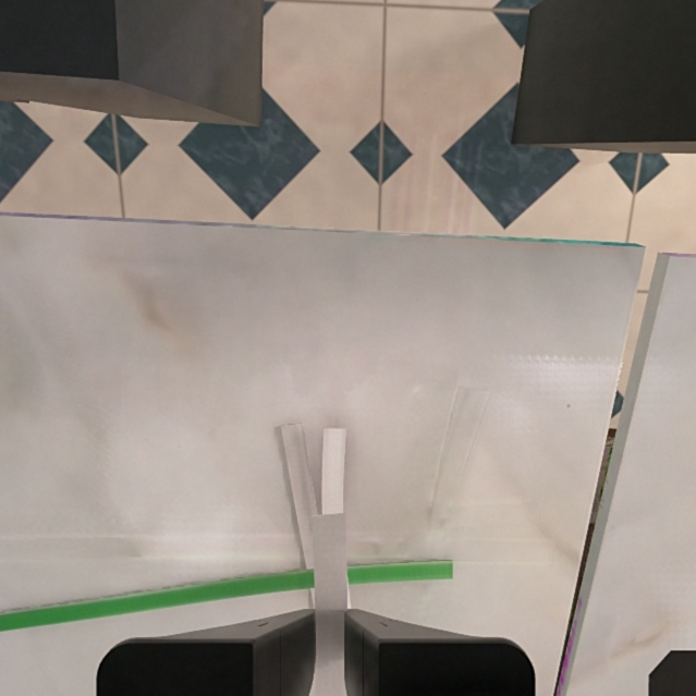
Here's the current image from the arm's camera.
Query: Report the depth value at the grey strip located at (300,454).
A. 95.2 centimeters B. 25.7 centimeters C. 49.4 centimeters
Result: B
Query: the long green strip located at (96,606) further than 20 centimeters from cam
A. No B. Yes
Result: B
Query: What distance separates point (265,686) from the camera?
A. 11.8 centimeters B. 16.5 centimeters C. 8.4 centimeters D. 6.0 centimeters
Result: A
Query: Need to know if point (1,17) is further from the camera than point (147,692).
A. Yes B. No
Result: A
